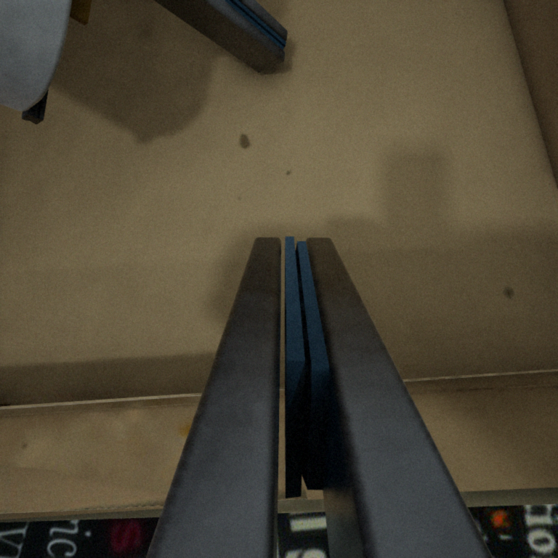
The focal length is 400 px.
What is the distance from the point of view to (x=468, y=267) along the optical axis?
0.195 metres

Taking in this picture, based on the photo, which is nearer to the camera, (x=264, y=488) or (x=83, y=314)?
(x=264, y=488)

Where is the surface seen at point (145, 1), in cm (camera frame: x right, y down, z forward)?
(-8.0, -16.7, 24.1)

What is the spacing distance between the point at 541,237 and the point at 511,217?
0.056ft

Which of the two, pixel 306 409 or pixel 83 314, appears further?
pixel 83 314

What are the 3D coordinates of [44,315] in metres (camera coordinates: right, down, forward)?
(-0.110, 0.017, 0.188)

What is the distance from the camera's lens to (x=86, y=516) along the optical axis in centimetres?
17.0

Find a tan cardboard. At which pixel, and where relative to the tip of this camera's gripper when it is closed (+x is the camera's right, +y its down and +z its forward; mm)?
[36, 486], offset (-103, 86, 69)

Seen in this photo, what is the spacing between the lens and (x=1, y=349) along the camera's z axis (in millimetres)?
184

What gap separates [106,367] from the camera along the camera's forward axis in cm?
18.2

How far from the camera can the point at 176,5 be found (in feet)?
0.579

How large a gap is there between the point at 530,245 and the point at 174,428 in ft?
0.624

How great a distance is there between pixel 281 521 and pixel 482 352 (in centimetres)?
13.4

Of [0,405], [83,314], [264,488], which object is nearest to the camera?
[264,488]

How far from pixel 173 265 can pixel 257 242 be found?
11.6 centimetres

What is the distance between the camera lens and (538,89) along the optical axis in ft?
0.713

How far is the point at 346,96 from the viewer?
0.223 m

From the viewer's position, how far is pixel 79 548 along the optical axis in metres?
0.210
